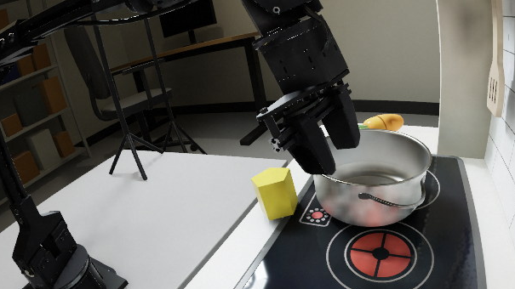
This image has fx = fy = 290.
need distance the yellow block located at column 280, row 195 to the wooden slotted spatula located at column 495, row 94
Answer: 0.242m.
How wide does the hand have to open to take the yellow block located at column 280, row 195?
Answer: 0.038m.
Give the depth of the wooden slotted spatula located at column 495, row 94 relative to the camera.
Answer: 0.199m.
